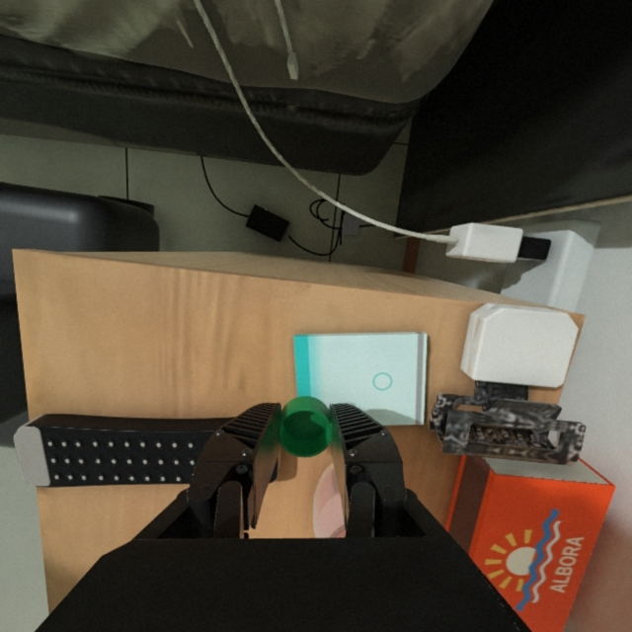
[request] Please determine how far apart the small white case at [539, 341] and the black marbled hair clip at [509, 422] are. Use centimeters. Answer in JSON.
[reply] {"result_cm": 5.4}
[request] How far back from the lens is the small white case at [539, 341], in centimeters? Answer in JSON.
[reply] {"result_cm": 18.5}
[request] I need to know which is nearer the camera, the spot at pixel [498, 490] or the white charger at [491, 249]. Answer in JSON.
[reply] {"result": "spot at pixel [498, 490]"}
[request] please estimate depth for the black marbled hair clip at [509, 422]
Use centimeters. Answer in JSON.
[reply] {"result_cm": 18.7}
[request] how far apart the green bottle cap at [309, 430] and the black tv remote at [56, 458]
Use centimeters. Answer in JSON.
[reply] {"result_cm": 18.4}
[request] How much more distant from the viewpoint is the black tv remote at [56, 458] than the green bottle cap at [309, 430], in centimeters? Answer in JSON.
[reply] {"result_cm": 3.2}
[request] Any idea how far the spot at pixel [407, 513] is from the white cable at [289, 168], in centimeters? Answer in JSON.
[reply] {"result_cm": 29.2}
